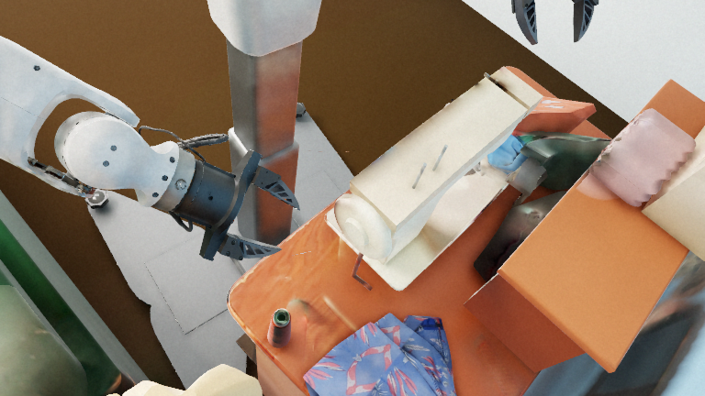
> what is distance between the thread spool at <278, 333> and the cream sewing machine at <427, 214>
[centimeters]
28.1cm
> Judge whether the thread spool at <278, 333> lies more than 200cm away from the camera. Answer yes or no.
no
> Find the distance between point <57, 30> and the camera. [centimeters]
191.7cm
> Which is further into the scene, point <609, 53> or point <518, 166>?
point <609, 53>
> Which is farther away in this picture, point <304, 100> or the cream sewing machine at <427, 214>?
point <304, 100>
